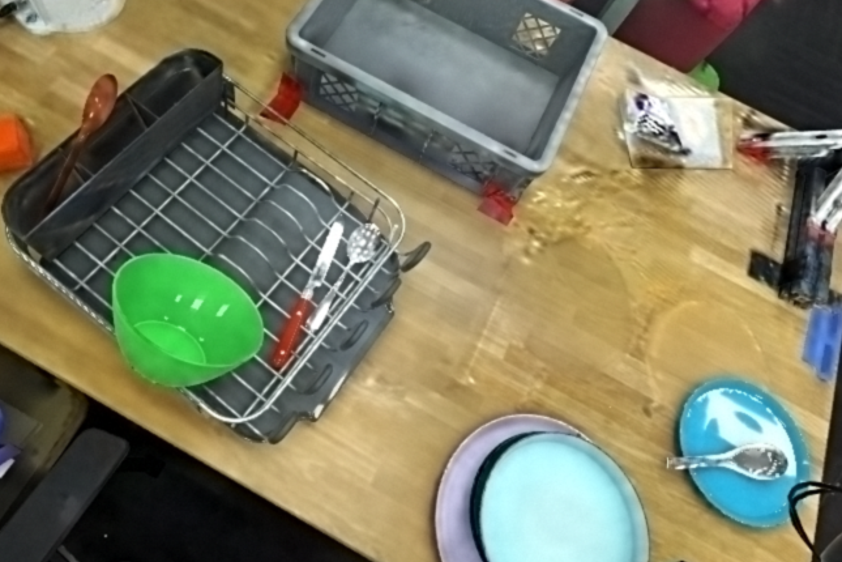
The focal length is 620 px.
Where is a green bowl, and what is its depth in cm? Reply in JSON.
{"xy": [153, 315], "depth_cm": 66.3}
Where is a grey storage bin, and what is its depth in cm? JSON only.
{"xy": [491, 110], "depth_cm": 96.5}
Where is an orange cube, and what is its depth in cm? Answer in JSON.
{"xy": [0, 154], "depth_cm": 77.6}
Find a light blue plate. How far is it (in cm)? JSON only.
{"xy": [546, 528], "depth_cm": 64.2}
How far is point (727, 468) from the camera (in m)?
0.783
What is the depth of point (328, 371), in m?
0.629
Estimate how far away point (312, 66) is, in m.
0.859
